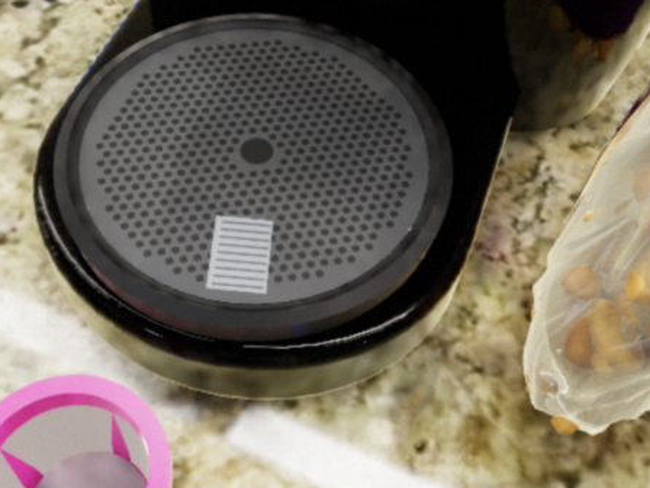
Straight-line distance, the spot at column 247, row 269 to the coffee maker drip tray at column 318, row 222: 2.6 cm.
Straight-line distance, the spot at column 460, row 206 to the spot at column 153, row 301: 10.0 cm.
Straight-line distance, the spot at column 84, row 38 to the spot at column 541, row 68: 18.0 cm.
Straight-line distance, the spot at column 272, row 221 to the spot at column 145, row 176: 4.1 cm.
